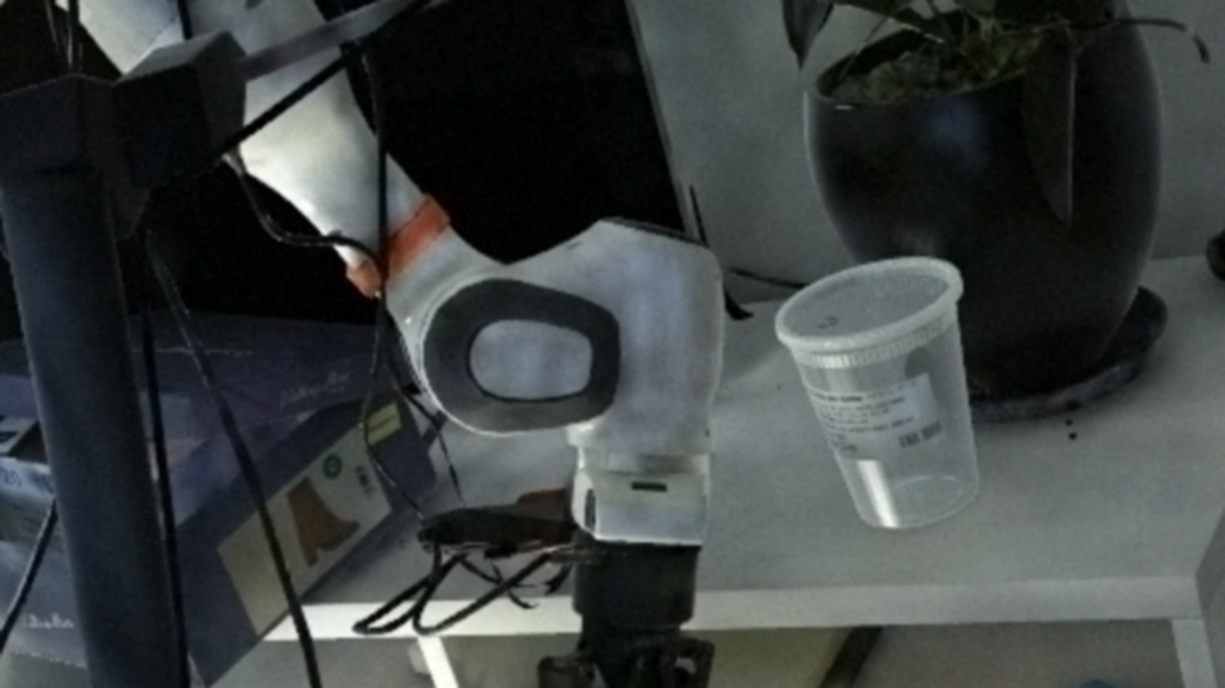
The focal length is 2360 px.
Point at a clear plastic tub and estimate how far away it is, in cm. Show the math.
Position in the image: (877, 392)
Edges: (828, 443), (968, 407)
Span in pixels = sqrt((968 - 828)^2 + (443 - 407)^2) = 145 px
Physical span: about 9.0 cm
Distance from the camera = focal length * physical span / span in pixels = 2360 * 9.0 / 145 = 146.5 cm
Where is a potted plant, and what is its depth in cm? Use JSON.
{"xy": [956, 154], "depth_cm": 148.1}
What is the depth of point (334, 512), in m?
1.711
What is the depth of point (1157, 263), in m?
1.758
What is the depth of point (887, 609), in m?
1.475
